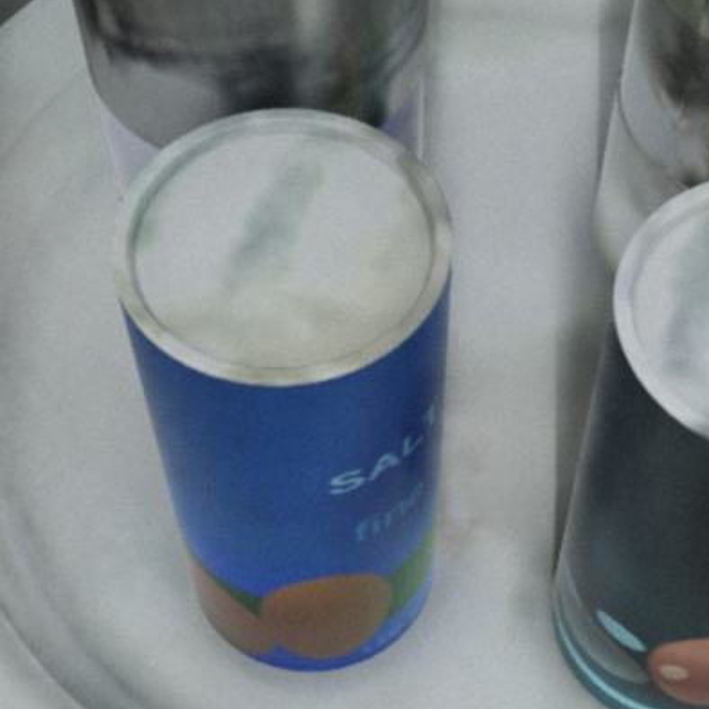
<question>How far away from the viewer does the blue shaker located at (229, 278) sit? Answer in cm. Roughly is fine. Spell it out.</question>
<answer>Nineteen centimetres.</answer>
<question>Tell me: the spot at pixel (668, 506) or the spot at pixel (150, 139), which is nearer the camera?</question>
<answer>The spot at pixel (668, 506).</answer>
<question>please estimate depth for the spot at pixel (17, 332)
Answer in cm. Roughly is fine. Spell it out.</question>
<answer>Twenty-nine centimetres.</answer>
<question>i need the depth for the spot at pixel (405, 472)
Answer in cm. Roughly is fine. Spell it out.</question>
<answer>Twenty-one centimetres.</answer>
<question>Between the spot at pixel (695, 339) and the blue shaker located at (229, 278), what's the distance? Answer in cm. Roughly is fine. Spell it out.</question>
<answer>Six centimetres.</answer>
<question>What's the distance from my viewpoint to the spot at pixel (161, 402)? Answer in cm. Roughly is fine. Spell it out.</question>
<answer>Twenty centimetres.</answer>
